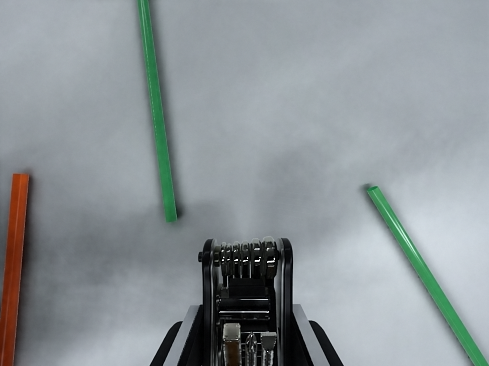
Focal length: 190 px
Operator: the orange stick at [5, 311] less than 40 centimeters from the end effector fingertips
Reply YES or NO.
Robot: YES
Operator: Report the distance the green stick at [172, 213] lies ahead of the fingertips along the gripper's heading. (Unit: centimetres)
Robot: about 3.8 centimeters
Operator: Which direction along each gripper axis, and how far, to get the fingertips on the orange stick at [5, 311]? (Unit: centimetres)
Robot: left 16.7 centimeters, down 2.0 centimeters, forward 3.6 centimeters
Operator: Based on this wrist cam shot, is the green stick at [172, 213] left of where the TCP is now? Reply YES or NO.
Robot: YES
